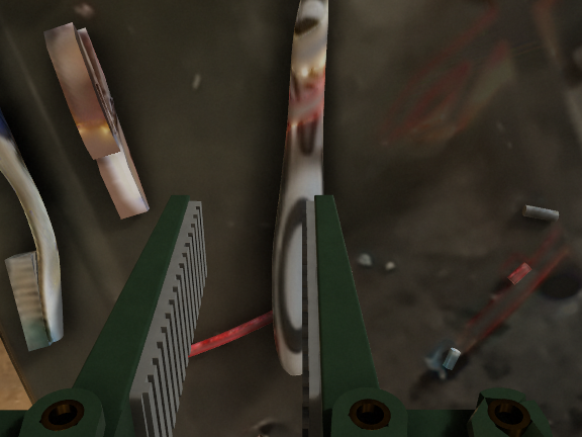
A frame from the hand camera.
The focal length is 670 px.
1. Which is nearer to the camera, would you say: the brown clothespin at (96, 119) or the spot at (340, 413)?
the spot at (340, 413)
2. Can you estimate how far the red wire at (213, 340) is from the brown clothespin at (96, 119)? Roughly is fine.
approximately 8 centimeters
3. More than 50 centimeters between the camera and the red wire at (213, 340)?
nope
